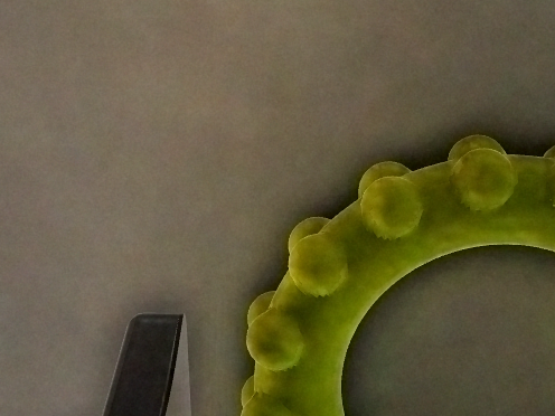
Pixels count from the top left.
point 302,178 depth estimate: 16.5 centimetres.
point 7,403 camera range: 17.5 centimetres.
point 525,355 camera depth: 17.4 centimetres.
